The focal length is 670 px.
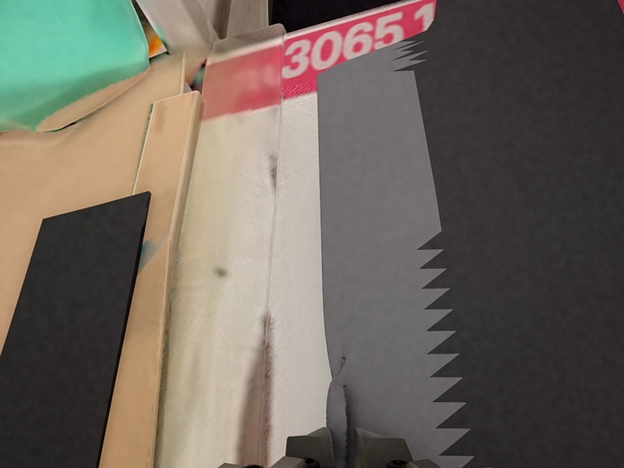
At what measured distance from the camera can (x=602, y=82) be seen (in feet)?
1.13

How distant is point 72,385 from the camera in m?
0.35

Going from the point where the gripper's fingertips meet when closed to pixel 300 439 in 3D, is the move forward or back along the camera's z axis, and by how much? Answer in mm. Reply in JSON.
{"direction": "back", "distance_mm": 39}

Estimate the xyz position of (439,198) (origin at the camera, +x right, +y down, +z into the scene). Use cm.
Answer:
(5.5, -1.5, 28.9)

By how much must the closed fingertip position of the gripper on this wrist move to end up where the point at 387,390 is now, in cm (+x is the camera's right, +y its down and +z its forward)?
(1.7, -1.1, 1.2)

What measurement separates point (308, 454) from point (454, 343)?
0.09 meters

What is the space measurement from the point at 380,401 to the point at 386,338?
25 mm

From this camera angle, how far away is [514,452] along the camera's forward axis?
22.2 cm

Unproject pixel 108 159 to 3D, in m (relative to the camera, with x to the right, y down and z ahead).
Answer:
(-0.140, -0.051, 0.462)

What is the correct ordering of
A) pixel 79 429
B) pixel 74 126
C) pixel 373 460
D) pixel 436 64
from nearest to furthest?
pixel 373 460, pixel 79 429, pixel 436 64, pixel 74 126

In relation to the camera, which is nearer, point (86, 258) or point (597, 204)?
point (597, 204)

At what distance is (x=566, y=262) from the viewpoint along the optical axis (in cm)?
26.8

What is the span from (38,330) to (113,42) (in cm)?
22.1

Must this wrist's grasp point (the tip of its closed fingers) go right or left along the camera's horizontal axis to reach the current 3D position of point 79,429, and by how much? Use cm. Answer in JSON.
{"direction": "left", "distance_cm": 12.4}

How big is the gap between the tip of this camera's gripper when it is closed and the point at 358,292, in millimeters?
58

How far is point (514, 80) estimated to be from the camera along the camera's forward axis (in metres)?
0.34

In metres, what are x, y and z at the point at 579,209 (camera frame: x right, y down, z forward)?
(0.114, -0.011, 0.286)

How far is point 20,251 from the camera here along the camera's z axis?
439 millimetres

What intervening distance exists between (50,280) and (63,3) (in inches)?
7.85

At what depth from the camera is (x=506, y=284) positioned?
26.1 cm

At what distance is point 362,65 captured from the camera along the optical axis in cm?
35.9

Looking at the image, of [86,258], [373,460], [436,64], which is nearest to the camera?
[373,460]

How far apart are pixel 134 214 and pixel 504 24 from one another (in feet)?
0.80

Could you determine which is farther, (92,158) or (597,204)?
(92,158)

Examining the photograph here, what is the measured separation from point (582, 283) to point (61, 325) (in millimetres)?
274

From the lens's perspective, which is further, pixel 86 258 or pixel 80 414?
pixel 86 258

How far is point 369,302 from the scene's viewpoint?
0.853 feet
